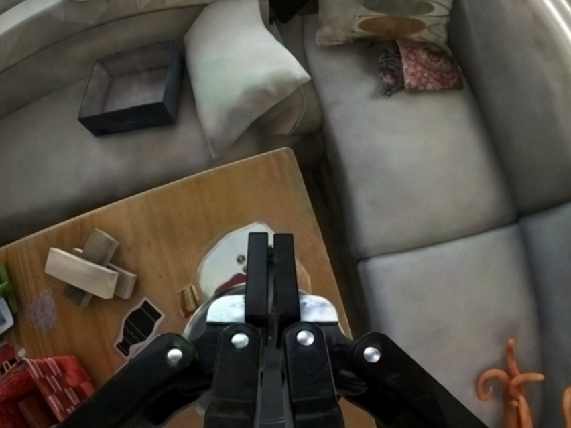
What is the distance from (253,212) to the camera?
0.303 meters

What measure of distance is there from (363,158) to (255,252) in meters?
0.796

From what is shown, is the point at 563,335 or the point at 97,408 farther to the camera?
the point at 563,335

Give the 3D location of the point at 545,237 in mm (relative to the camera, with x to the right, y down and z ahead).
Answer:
(812, 67, 772)

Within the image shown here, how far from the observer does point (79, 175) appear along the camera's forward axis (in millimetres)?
894

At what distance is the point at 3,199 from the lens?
851mm

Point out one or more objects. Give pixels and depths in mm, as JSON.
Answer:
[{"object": "wooden block", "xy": [74, 266], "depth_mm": 242}, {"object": "cream pillow", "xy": [216, 60], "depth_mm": 813}, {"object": "open box", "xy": [149, 105], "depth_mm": 820}]

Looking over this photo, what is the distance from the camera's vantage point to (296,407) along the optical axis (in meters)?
0.066

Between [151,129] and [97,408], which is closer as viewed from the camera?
[97,408]

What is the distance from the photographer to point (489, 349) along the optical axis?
2.577 ft

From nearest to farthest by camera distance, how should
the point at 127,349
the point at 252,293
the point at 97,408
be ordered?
the point at 97,408 → the point at 252,293 → the point at 127,349

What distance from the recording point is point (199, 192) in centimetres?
30.5

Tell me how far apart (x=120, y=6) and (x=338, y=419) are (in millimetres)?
1232

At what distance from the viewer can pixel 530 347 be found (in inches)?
31.16

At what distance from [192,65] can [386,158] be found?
2.074 feet

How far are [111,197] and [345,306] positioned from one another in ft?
3.039

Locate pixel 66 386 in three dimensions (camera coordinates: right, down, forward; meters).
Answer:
(-0.199, 0.158, 0.216)

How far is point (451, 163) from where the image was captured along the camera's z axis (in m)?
0.870
